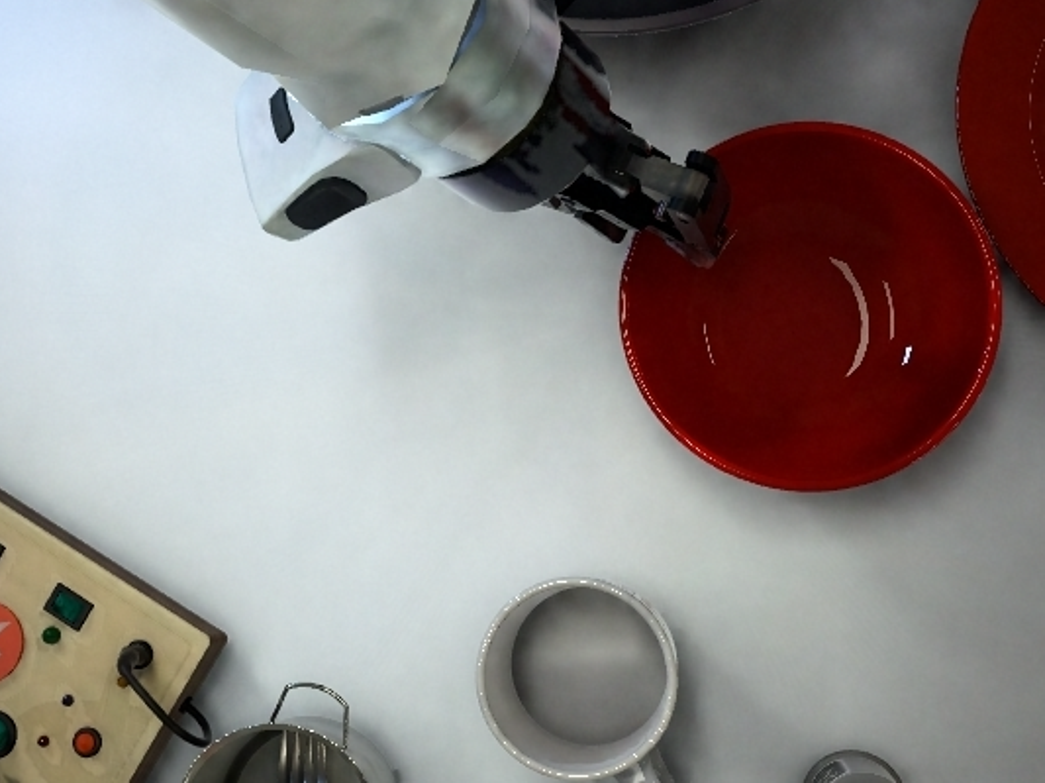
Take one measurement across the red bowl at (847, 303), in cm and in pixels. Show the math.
True size ≈ 16.2 cm
Edge pixels: (692, 451), (935, 166)
Size in pixels = √((935 - 692)² + (451 - 166)²) = 375 px
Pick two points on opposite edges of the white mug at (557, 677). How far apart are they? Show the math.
True size ≈ 8.2 cm
Edge pixels: (476, 675), (678, 682)
Size in pixels = √((678 - 476)² + (682 - 675)²) = 202 px
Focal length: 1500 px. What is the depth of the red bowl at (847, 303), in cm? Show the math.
Distance from the camera = focal length · true size / size in pixels = 1500 · 16.2 / 375 = 64.8 cm
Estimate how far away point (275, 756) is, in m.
0.728
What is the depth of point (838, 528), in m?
0.696
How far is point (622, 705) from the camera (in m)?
0.697
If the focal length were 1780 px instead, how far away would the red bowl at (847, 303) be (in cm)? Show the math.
Distance from the camera = focal length · true size / size in pixels = 1780 · 16.2 / 375 = 76.9 cm
